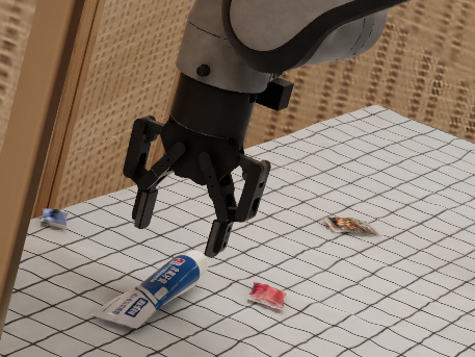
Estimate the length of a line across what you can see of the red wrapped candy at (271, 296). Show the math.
Actual size ≈ 3.4 cm
Edges: (251, 289), (283, 300)
Apparent size = √((283 - 251)² + (300 - 289)²) = 34 px
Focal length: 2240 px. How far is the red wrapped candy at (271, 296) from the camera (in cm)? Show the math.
Depth = focal length · actual size / apparent size = 2240 · 3.4 / 34 = 224.0 cm
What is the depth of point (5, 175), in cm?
169.2
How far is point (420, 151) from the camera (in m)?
2.936
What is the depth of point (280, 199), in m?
2.570
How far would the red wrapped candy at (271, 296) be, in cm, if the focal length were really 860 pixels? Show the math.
Depth = focal length · actual size / apparent size = 860 · 3.4 / 34 = 86.0 cm
